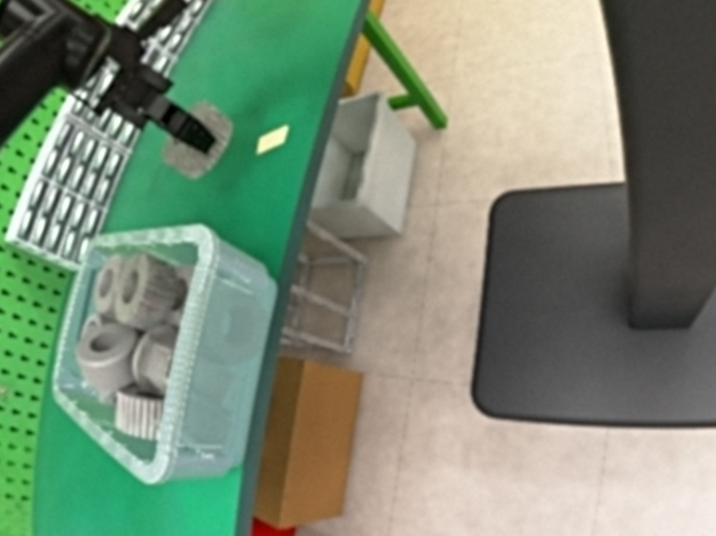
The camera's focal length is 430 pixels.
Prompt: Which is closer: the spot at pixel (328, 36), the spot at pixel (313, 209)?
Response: the spot at pixel (328, 36)

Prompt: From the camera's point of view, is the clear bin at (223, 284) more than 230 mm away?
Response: yes

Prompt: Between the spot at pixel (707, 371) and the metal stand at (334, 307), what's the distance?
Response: 1090 mm

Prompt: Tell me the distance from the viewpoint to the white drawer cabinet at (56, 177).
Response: 887 mm

